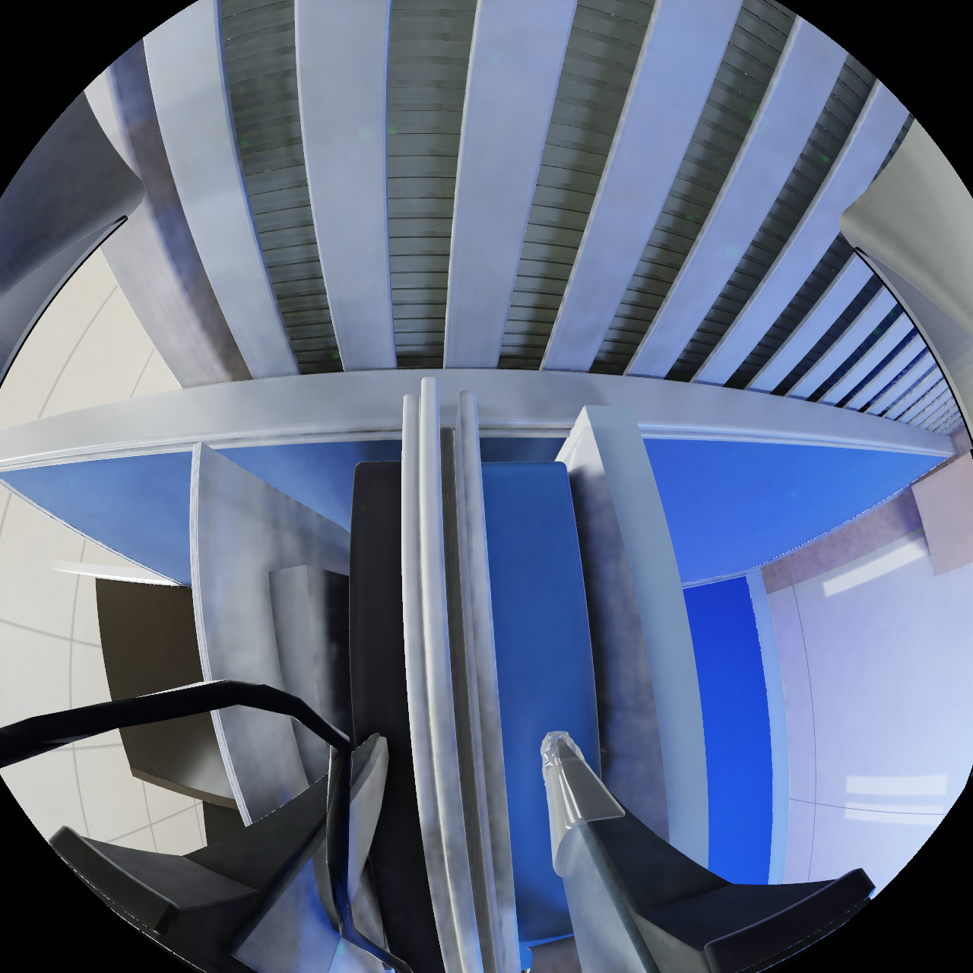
I need to move sideways to line up with the point at (703, 177), and the move is 9 cm to the right.
Aligning the TCP with the point at (399, 251) requires a shift to the left.
The remaining forward travel before the fingers are even with the point at (461, 51) is 1 cm.
